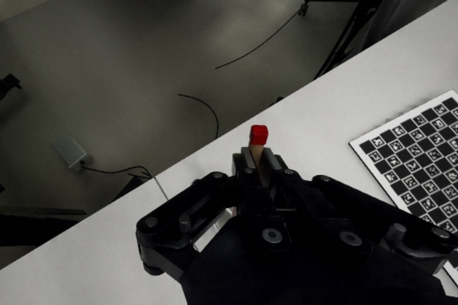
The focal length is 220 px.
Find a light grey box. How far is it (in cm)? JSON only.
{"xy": [70, 155], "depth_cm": 110.6}
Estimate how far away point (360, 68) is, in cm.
42.6
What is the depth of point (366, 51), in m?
0.438
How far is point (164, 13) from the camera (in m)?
1.475
